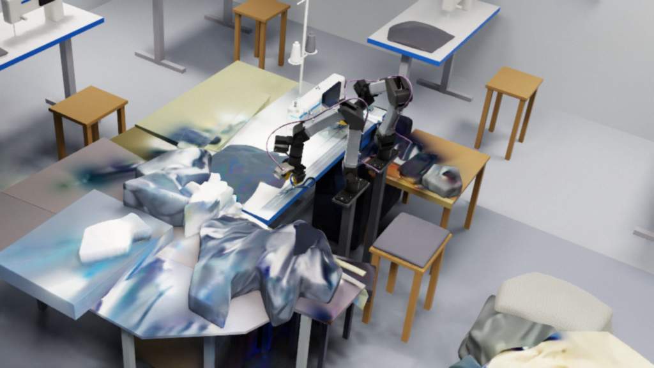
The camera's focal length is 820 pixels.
Along the camera's viewing axis, pixel (601,288) is 4.36 m out.
Relative to the camera, the dark stool at (326,334) sits at a depth of 3.58 m.
In the depth comparison of pixel (11,52) and pixel (512,320), the closer one is pixel (512,320).
